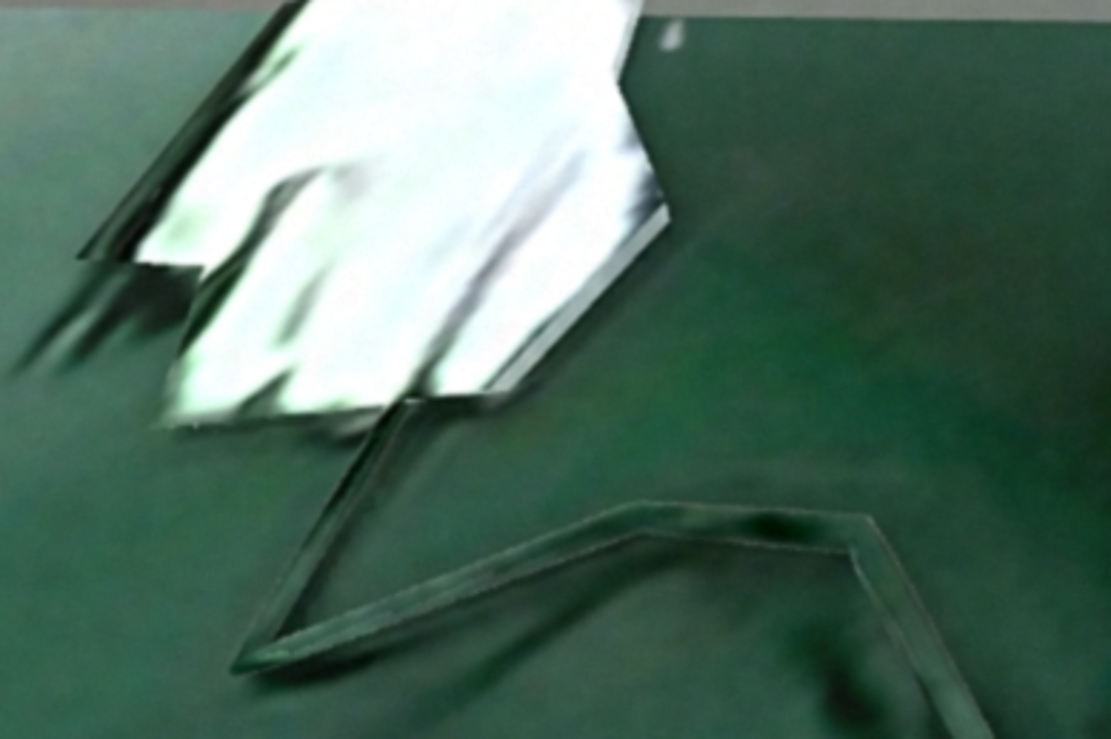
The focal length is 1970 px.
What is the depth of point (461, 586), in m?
0.350
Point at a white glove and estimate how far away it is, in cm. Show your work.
Position in the image: (421, 98)
Opposite edges: (109, 259), (638, 136)
Size in the image = √((638 - 109)² + (259 - 136)²) = 543 px
Physical size ≈ 11.7 cm
Depth = focal length × physical size / size in the image = 1970 × 11.7 / 543 = 42.4 cm
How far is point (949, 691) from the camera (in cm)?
31.8
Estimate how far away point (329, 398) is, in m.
0.386
